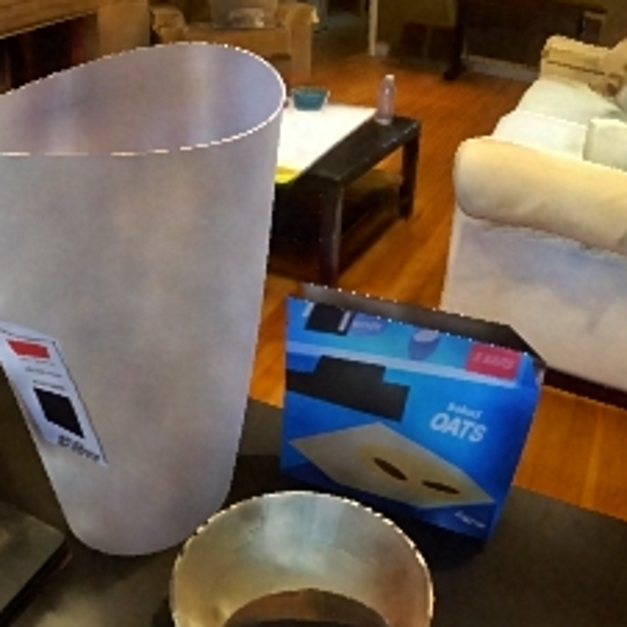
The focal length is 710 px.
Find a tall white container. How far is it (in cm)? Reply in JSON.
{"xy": [92, 167], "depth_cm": 30.6}
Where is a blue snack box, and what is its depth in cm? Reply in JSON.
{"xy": [353, 389], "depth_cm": 51.1}
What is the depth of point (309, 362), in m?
0.52
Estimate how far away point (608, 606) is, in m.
0.46
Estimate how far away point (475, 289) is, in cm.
182.2
